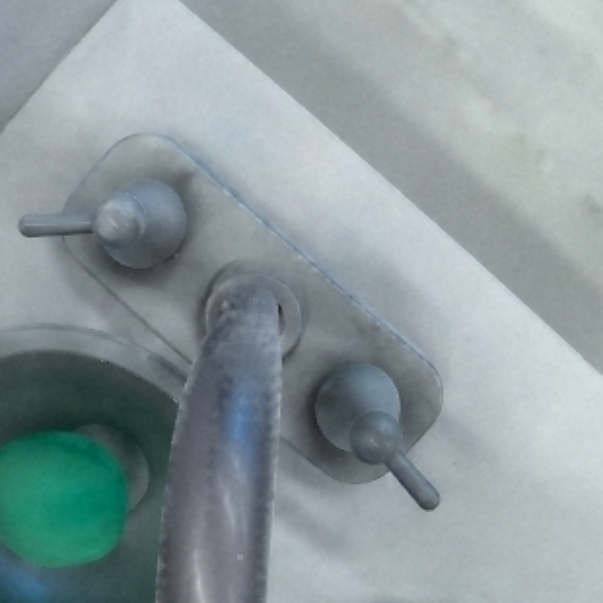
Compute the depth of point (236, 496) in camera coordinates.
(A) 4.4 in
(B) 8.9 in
A
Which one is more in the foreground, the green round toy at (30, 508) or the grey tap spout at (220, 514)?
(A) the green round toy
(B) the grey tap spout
B
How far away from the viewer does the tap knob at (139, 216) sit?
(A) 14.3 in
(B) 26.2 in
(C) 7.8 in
C
